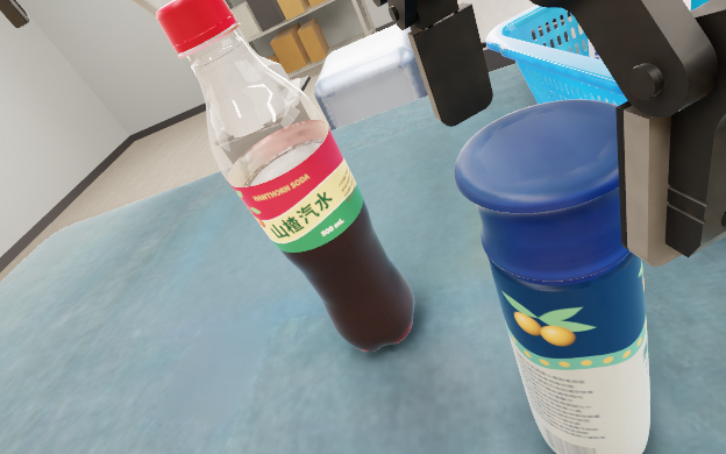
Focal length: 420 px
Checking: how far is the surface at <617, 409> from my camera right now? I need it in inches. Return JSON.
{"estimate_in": 6}
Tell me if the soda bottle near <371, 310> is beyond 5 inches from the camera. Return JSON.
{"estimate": true}
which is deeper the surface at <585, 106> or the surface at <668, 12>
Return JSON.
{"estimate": "surface at <585, 106>"}
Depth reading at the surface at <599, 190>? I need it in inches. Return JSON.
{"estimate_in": 4}
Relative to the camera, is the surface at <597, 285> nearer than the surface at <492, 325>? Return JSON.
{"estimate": true}
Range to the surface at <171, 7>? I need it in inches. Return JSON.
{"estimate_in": 7}
